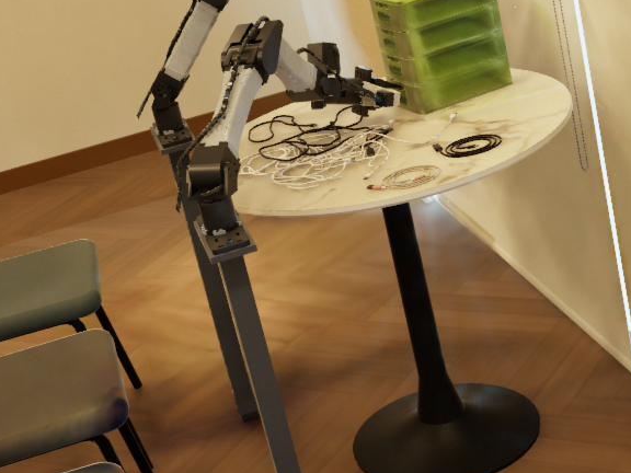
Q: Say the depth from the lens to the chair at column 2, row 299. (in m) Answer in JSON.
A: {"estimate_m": 3.32}
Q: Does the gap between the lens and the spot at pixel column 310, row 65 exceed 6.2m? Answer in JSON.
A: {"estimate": false}
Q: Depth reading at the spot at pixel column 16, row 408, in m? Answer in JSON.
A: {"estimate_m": 2.76}
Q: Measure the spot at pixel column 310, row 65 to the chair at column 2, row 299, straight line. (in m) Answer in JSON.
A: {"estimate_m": 1.01}
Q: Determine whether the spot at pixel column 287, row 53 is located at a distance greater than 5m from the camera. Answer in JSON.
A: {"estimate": false}
